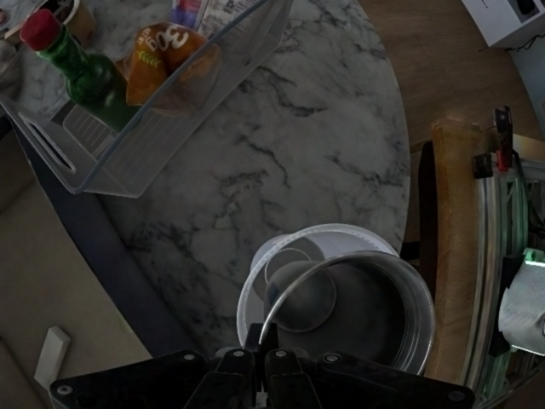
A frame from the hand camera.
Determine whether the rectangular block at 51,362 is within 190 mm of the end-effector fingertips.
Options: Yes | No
No

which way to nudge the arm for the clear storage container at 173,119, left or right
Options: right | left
left

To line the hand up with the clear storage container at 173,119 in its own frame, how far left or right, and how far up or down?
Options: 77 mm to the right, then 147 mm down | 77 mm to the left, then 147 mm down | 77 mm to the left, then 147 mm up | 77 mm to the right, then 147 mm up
77 mm to the left, then 147 mm up

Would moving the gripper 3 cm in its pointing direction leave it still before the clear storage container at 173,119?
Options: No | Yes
Yes

